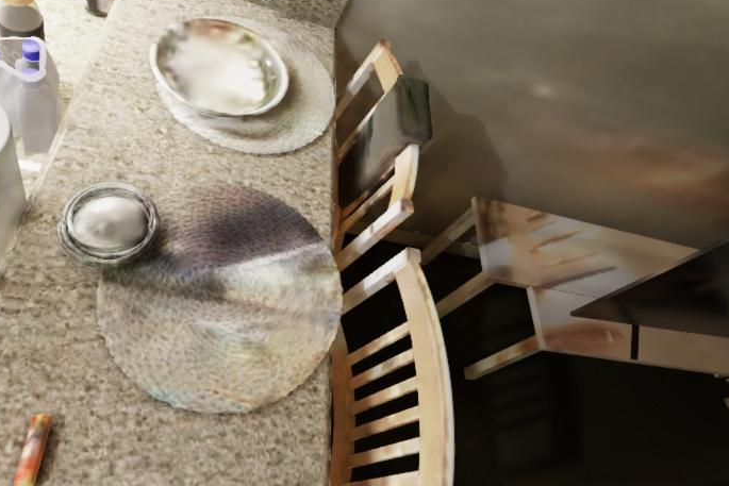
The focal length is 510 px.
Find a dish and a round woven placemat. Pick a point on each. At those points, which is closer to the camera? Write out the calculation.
Dish: pixel (253, 70), depth: about 109.5 cm
Round woven placemat: pixel (249, 341), depth: about 78.5 cm
Depths: 78.5 < 109.5
Answer: round woven placemat
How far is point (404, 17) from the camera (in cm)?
128.5
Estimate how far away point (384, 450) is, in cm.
84.5
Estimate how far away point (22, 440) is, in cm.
62.2
